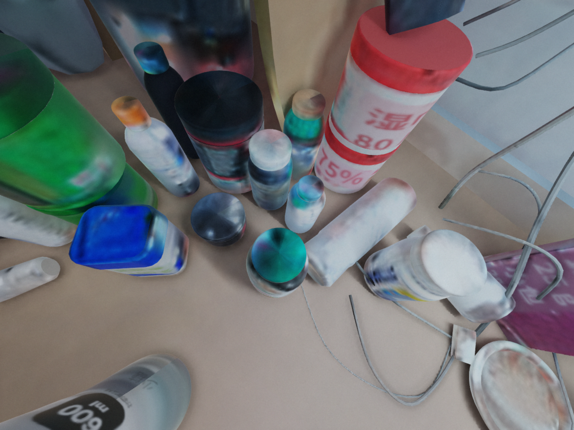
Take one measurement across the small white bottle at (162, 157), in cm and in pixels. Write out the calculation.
True size ≈ 4.6 cm
Edge pixels: (149, 170), (178, 143)
Apparent size = √((178 - 149)² + (170 - 143)²) = 40 px
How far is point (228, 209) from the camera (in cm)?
23.7
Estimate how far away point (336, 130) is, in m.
0.22
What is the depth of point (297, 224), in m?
0.24
